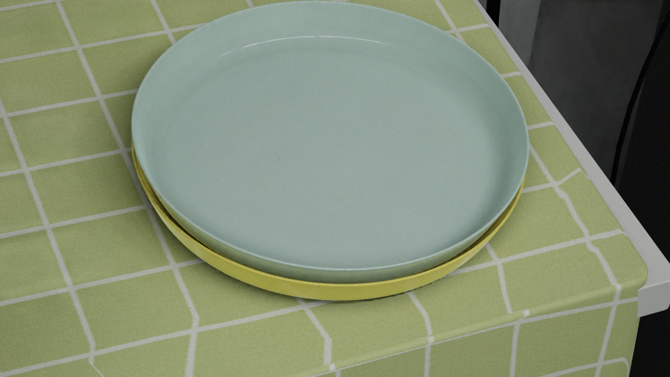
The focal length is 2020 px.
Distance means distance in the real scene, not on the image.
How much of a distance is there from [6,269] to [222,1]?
0.710ft

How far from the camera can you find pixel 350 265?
893mm

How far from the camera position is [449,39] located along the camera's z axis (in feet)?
3.229

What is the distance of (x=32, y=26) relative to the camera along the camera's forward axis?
101.6cm

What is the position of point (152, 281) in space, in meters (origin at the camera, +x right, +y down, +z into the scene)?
(-0.081, 0.041, 0.896)

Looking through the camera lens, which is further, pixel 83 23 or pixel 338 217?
pixel 83 23

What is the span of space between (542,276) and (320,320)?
106 mm

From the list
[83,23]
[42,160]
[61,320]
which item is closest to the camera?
[61,320]

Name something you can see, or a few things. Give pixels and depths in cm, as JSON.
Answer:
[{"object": "pale green plate", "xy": [342, 100], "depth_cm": 97.2}]

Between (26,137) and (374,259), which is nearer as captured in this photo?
(374,259)

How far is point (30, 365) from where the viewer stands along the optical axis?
856mm

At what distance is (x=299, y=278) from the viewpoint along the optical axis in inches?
34.50

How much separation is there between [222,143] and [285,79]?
5.6cm

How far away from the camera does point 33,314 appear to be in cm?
87.7

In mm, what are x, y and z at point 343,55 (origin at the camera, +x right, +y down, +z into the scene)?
(4, -66, 996)

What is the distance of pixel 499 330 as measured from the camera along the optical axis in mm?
898

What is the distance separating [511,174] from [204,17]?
195 mm

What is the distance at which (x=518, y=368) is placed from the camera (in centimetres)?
92.3
